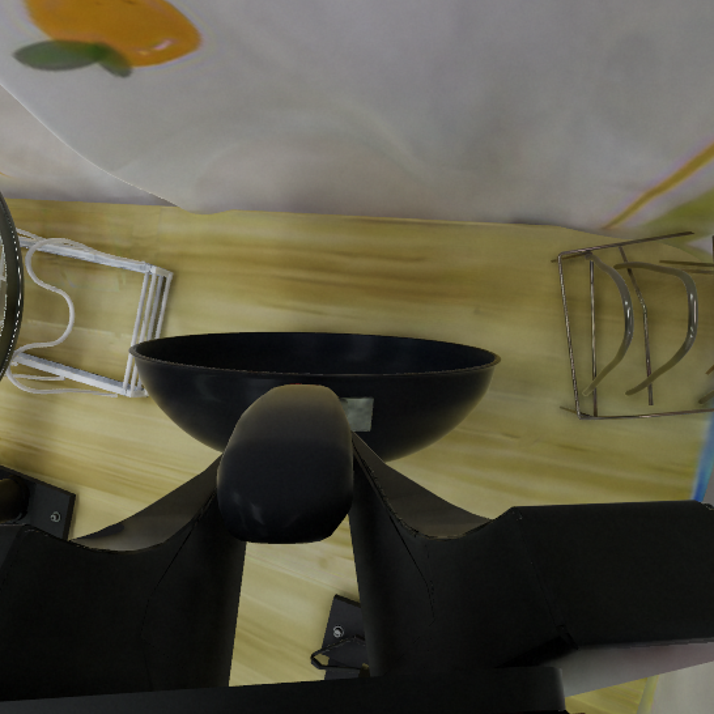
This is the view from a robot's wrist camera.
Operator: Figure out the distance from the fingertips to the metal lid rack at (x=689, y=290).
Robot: 0.33 m
